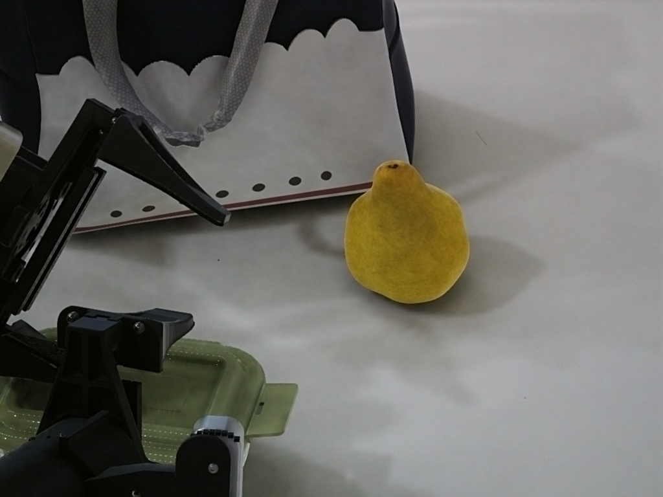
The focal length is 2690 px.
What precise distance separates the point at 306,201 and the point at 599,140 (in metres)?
0.192

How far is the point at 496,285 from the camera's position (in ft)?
5.138

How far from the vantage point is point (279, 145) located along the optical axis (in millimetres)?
1585

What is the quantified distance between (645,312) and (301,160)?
8.82 inches

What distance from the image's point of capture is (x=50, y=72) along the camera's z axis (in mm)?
1559

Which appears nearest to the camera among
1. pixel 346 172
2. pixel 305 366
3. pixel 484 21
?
pixel 305 366

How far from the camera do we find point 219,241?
1606 mm

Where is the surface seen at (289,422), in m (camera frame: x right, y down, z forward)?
(-0.023, 0.095, 1.472)

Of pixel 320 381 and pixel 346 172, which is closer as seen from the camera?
pixel 320 381

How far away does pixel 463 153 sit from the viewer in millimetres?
1673

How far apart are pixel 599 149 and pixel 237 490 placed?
21.51 inches

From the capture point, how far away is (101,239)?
1.610m

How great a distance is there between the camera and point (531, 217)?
1618 mm

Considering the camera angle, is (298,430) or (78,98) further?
(78,98)

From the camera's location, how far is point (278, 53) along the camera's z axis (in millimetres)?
1542

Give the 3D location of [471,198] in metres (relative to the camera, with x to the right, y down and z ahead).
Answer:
(0.085, -0.030, 1.635)

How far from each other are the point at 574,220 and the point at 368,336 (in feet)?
0.540

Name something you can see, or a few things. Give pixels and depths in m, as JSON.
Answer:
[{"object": "yellow pear", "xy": [429, 247], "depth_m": 1.514}]
